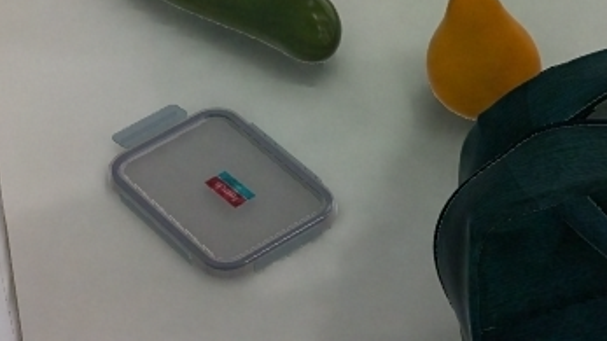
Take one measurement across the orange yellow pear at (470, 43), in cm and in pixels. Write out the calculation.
Real span: about 6.2 cm
Edges: (426, 77), (510, 14)
Span in the image = sqrt((510 - 426)^2 + (77 - 14)^2) = 105 px
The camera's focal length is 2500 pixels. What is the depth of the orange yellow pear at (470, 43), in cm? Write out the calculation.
Depth = focal length * real span / span in the image = 2500 * 6.2 / 105 = 147.6 cm
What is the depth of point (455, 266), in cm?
119.7
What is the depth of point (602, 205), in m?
1.166
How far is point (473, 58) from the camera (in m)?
1.442
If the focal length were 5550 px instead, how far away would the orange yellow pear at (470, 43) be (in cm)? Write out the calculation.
Depth = focal length * real span / span in the image = 5550 * 6.2 / 105 = 327.7 cm
